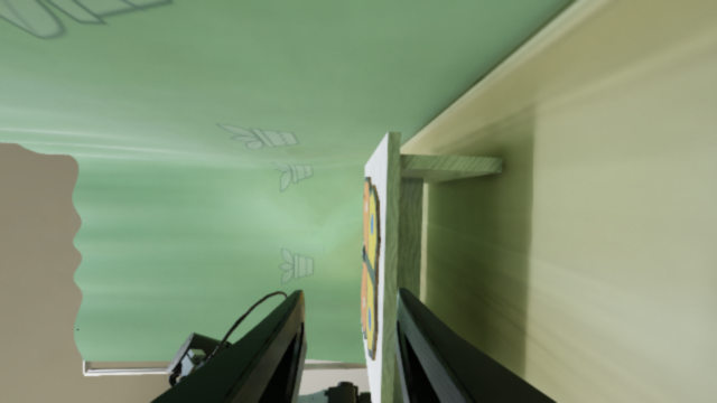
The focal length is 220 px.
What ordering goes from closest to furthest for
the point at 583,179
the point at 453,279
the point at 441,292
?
the point at 583,179 → the point at 453,279 → the point at 441,292

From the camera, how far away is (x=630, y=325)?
0.330ft

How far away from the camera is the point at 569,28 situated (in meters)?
0.131

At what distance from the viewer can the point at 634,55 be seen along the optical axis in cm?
10.1

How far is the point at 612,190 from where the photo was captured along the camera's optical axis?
0.109 metres

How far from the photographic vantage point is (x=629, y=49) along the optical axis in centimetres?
10.3

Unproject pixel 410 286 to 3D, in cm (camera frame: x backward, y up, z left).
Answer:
(-25.7, -9.9, -6.1)

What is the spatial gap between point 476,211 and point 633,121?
12.7 cm

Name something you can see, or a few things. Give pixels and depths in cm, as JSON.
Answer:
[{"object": "butterfly", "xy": [376, 235], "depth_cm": 18.7}]

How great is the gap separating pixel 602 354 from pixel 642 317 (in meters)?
0.030

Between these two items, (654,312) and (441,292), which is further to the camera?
(441,292)

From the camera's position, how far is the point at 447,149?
0.285 m

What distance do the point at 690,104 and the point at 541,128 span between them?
0.065 meters

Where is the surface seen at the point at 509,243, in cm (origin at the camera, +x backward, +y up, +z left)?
(-17.5, -3.4, -12.0)

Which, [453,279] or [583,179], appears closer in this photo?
[583,179]

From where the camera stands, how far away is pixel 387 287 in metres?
0.168

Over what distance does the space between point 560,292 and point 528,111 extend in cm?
12.4

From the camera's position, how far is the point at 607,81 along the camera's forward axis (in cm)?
11.2
